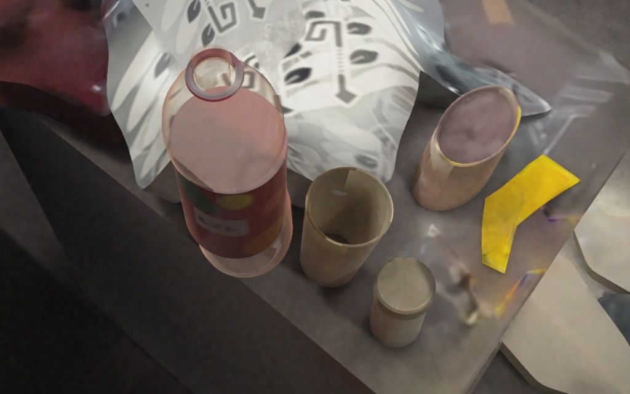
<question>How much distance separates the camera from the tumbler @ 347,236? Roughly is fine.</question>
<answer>34 in</answer>
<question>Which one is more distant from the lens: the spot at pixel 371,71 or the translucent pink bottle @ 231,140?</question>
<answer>the spot at pixel 371,71</answer>
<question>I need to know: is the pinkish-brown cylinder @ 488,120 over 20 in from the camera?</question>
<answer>yep</answer>
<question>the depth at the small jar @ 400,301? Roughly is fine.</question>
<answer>30 in</answer>
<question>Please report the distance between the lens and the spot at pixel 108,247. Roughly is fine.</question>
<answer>45 in</answer>
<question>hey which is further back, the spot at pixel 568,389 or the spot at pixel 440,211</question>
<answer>the spot at pixel 568,389</answer>
